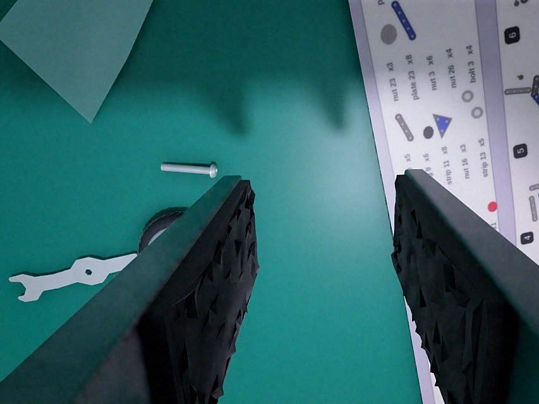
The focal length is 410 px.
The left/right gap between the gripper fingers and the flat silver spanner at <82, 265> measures 10.5 cm to the left.
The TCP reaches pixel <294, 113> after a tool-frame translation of 1.1 cm to the left, 1.6 cm up and 7.8 cm forward.
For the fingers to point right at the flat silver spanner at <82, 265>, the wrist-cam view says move down.
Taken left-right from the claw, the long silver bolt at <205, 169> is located 4.7 cm to the left.
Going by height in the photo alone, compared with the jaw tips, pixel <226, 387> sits lower.
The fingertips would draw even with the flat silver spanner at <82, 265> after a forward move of 7.5 cm.
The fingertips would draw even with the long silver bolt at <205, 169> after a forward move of 7.3 cm.
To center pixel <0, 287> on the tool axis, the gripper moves 14.4 cm to the left and 6.1 cm down.
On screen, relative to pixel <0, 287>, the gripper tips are higher.
